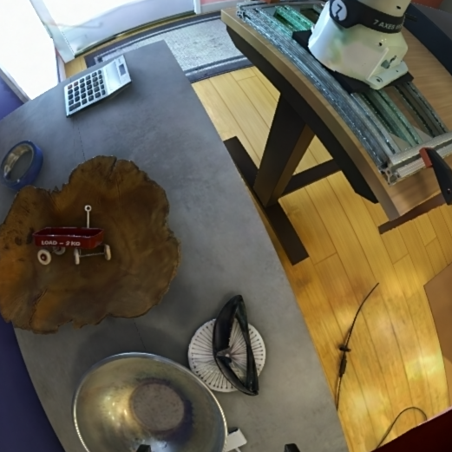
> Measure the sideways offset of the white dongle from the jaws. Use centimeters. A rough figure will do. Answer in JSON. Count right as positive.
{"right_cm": 3}
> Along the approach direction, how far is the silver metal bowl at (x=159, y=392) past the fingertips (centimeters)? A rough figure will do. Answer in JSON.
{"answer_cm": 20}
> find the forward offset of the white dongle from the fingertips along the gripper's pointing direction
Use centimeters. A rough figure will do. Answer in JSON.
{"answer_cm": 19}
